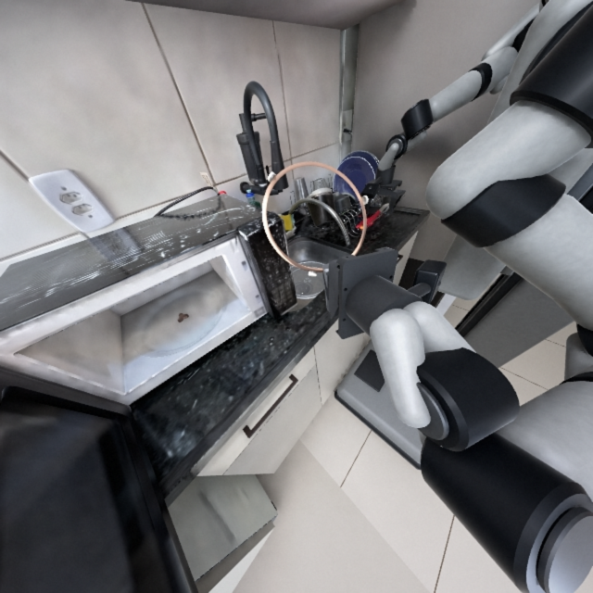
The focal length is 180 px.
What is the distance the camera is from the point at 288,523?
820 mm

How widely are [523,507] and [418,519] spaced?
117.9 cm

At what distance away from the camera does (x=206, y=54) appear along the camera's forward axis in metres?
0.489

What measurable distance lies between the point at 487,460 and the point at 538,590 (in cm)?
5.2

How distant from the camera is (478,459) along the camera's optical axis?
11.2 centimetres

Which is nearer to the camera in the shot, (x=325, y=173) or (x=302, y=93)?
(x=302, y=93)

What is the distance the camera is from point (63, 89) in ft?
1.199

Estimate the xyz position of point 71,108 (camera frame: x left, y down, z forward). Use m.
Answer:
(0.478, -0.399, 0.381)

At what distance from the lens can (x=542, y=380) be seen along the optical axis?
41.84 inches

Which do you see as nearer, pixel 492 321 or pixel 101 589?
pixel 101 589

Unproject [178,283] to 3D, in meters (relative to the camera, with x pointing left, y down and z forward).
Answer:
(0.396, -0.042, 0.601)

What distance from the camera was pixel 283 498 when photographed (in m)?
0.874

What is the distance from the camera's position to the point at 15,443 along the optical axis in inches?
7.70

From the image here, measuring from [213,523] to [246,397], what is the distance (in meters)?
0.361

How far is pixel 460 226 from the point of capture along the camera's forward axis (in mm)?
232

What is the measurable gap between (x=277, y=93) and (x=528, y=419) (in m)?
1.023

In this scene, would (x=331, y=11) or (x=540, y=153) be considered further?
(x=331, y=11)
